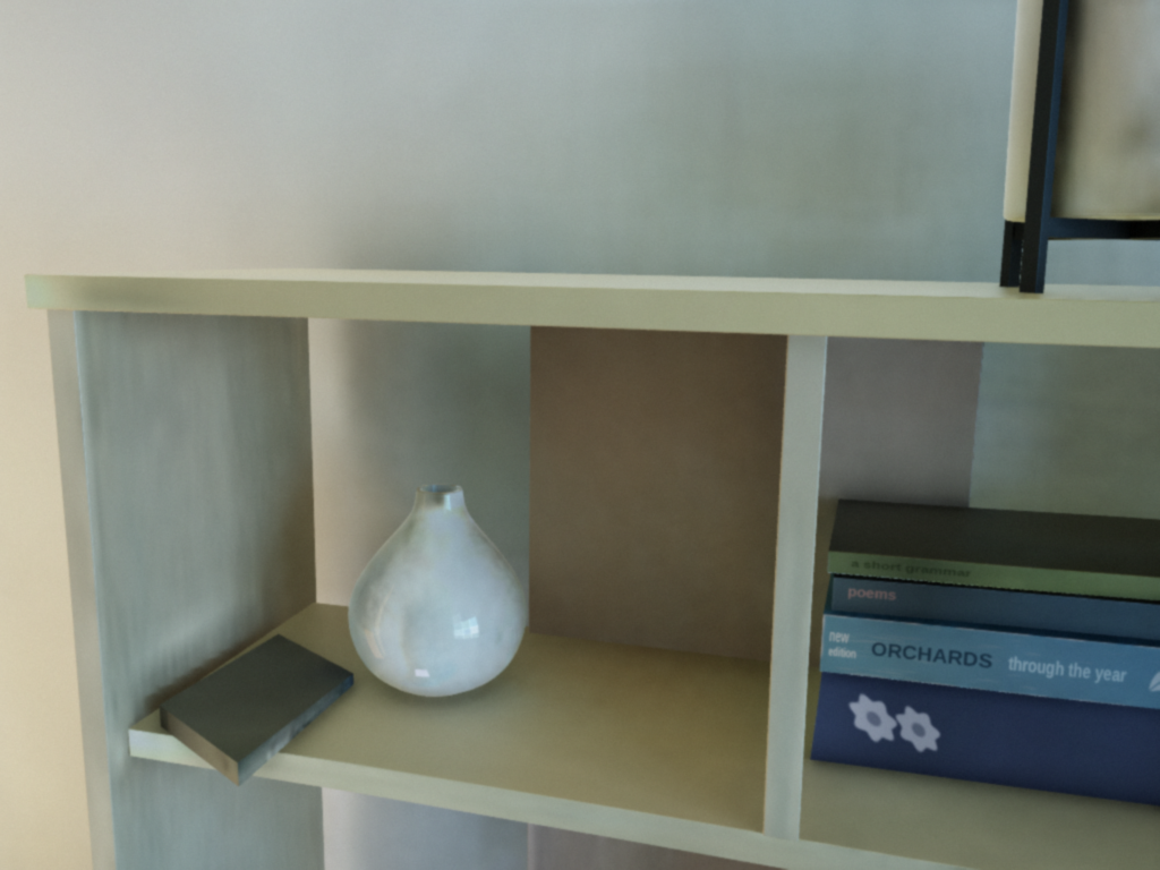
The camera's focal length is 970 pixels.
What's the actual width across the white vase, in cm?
10.9
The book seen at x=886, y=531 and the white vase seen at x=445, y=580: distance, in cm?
26.6
